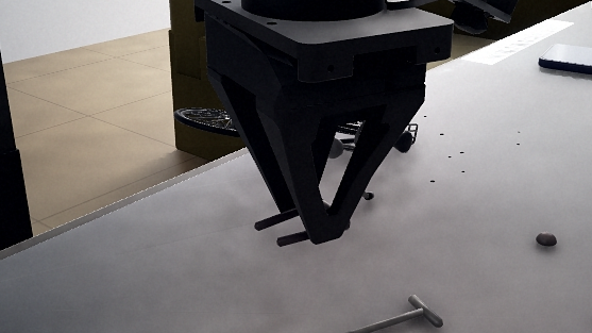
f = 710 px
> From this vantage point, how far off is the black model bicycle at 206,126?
37.0 cm
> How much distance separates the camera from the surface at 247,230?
37.0 cm
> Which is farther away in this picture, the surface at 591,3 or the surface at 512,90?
the surface at 591,3
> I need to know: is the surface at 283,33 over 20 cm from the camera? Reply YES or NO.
YES
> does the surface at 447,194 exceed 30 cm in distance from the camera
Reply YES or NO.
YES
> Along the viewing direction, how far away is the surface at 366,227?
37.4 cm
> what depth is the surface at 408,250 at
35.2 cm
